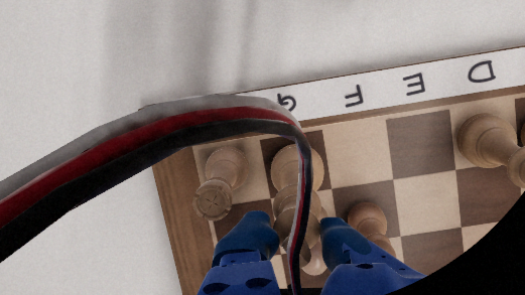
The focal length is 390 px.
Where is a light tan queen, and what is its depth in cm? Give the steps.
Pixel: (487, 132)
Edges: (490, 168), (511, 125)
Size in pixels = sqrt((511 - 490)^2 + (168 - 125)^2) = 48 px
Real size ≈ 2.8 cm
Depth = focal length * real size / size in pixels = 390 * 2.8 / 48 = 22.8 cm
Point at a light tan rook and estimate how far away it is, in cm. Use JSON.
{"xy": [216, 204], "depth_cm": 19.3}
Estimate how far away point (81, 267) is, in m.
0.272
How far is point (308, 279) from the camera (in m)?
0.259
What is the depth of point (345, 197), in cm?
24.9
